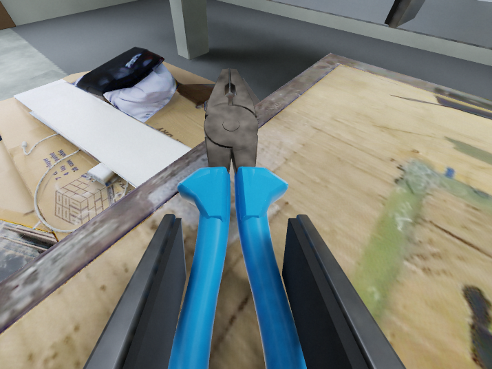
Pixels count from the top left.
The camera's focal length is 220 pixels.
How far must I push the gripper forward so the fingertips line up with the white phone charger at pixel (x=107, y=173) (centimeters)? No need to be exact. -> 32 centimeters
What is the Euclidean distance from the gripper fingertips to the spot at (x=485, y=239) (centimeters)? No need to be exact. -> 14 centimeters
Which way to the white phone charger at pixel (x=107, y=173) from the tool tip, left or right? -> Left
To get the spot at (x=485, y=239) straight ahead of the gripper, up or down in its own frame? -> Down
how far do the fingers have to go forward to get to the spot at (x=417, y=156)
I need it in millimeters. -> 83 millimeters
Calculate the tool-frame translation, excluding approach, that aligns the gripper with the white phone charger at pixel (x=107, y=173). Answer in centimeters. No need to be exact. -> 24 centimeters left; 12 centimeters down
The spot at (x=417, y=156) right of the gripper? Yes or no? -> Yes
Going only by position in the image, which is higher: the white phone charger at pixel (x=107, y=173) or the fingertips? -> The white phone charger at pixel (x=107, y=173)
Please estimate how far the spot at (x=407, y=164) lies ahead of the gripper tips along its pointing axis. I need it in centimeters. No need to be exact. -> 8 centimeters
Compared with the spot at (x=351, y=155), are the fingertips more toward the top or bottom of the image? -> Bottom
